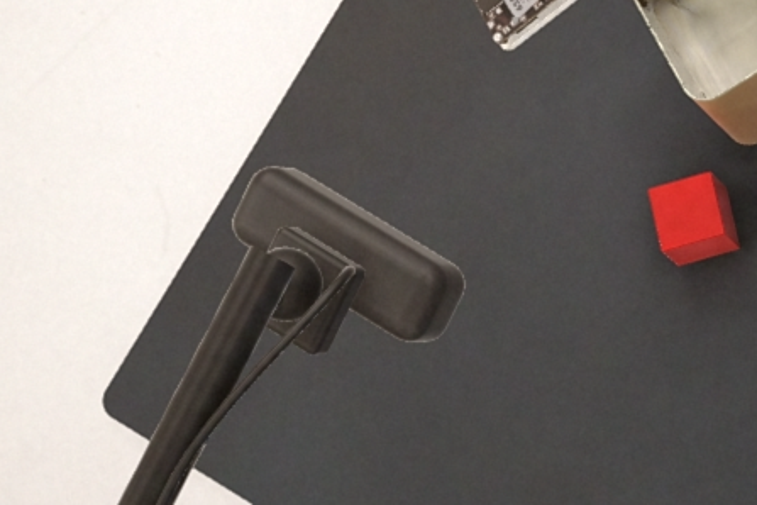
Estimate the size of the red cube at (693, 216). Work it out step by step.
Actual size ≈ 3.8 cm
Edge pixels: (683, 179), (704, 257)
Size in pixels = √((704 − 683)² + (257 − 179)²) = 81 px
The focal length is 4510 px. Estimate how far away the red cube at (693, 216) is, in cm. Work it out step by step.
Depth = focal length × actual size ÷ size in pixels = 4510 × 3.8 ÷ 81 = 211.6 cm
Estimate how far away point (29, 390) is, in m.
2.11
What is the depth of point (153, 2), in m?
2.14
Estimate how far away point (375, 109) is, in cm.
209.5
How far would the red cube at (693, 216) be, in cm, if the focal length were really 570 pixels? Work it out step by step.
Depth = focal length × actual size ÷ size in pixels = 570 × 3.8 ÷ 81 = 26.7 cm
